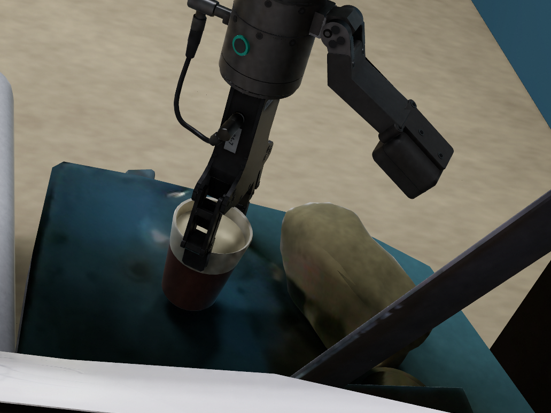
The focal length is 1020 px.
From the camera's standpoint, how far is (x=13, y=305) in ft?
2.885

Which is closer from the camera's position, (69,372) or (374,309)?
(69,372)

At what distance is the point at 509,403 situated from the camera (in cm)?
85.7

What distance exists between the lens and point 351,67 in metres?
0.640

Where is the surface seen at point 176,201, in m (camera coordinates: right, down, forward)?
(-0.089, -0.005, 0.914)

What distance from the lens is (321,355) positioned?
570 millimetres

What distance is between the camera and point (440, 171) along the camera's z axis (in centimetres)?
66.2

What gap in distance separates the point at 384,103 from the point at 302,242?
209 millimetres

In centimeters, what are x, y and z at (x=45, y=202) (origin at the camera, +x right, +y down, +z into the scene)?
(-19.5, -0.3, 86.0)

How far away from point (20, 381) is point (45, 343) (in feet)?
1.339

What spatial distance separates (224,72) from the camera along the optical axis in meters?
0.665

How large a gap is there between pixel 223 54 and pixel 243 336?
256mm

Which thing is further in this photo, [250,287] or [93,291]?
[250,287]

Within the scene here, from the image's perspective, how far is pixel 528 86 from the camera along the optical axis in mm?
1976

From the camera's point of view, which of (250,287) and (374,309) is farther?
(250,287)

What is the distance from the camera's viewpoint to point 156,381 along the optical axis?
0.448 m

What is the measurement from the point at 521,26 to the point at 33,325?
1.492 meters
